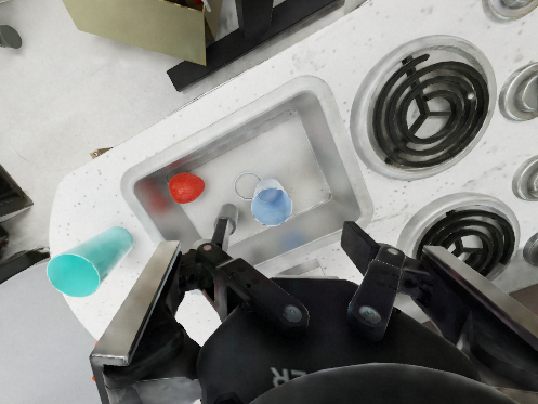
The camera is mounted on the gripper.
Q1. Tell me if the tool tip is pointed at the blue cup @ 265,200 with no more than 0.02 meters of miss. Write 1 for yes and 0 for no.
A1. 0

Q2. Tell me if the tool tip is pointed at point 389,177 with no more than 0.051 meters of miss. Write 1 for yes and 0 for no.
A2. 0

Q3. Tell me if the tool tip is pointed at the red rounded fruit with no more than 0.05 meters of miss. Write 1 for yes and 0 for no.
A3. 0

